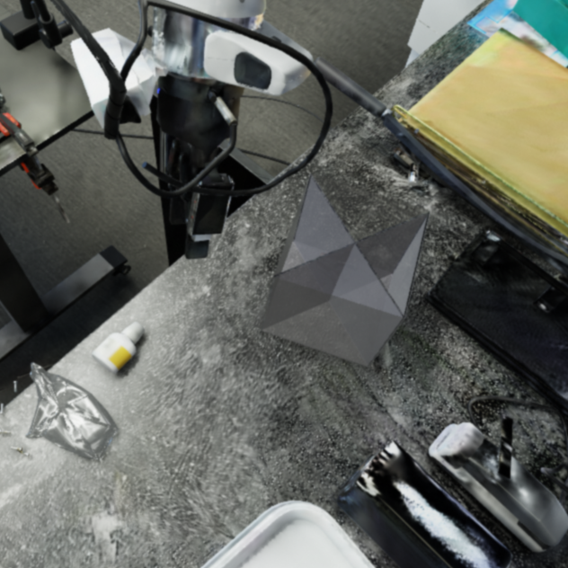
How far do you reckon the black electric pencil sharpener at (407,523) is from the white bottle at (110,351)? around 39.5 cm
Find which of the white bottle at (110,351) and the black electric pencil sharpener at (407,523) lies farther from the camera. the white bottle
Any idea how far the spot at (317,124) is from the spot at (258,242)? around 137.3 cm
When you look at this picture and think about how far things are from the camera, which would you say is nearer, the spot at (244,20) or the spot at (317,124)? the spot at (244,20)
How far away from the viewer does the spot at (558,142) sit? around 93.1 cm
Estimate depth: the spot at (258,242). around 85.0 cm
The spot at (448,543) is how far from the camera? around 59.3 cm
